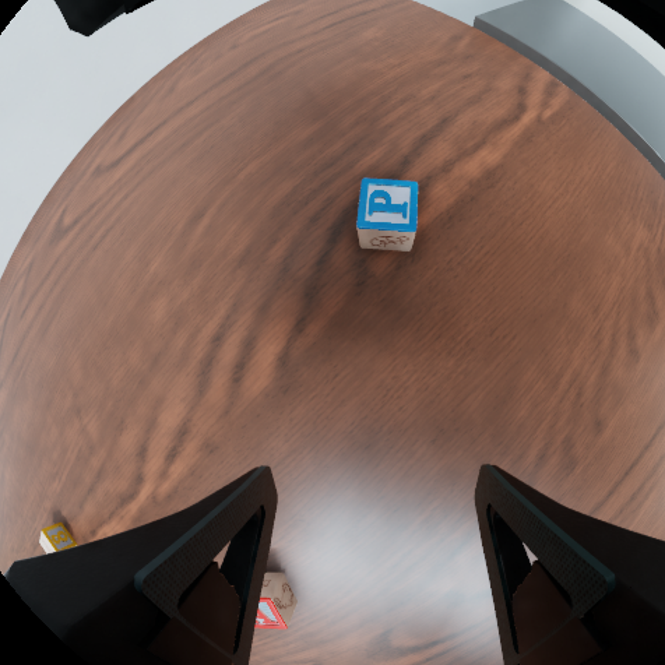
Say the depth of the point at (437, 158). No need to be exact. 7 inches
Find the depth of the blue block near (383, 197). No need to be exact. 6 inches
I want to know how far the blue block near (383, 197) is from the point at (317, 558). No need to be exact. 9 inches
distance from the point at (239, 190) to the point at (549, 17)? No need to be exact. 16 inches
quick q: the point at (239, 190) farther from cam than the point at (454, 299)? Yes
